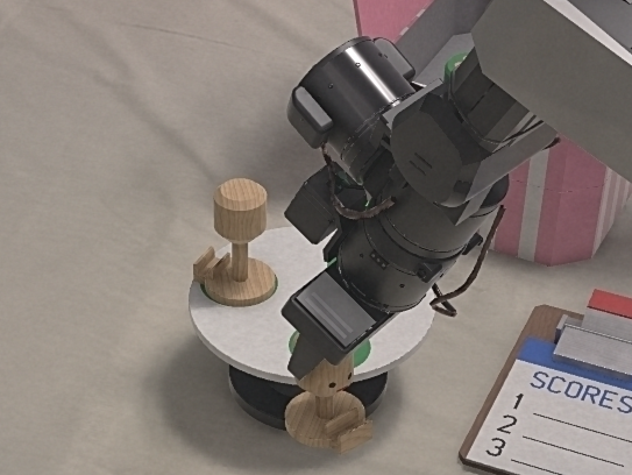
farther target (pixel (355, 185), the clipboard seen at (615, 328))	The clipboard seen at (615, 328).
estimated depth of the stand seen at (233, 203)	121 centimeters.
viewer distance to the score card seen at (591, 422)	127 centimeters.
pixel (190, 348) z distance from camera	133 centimeters.
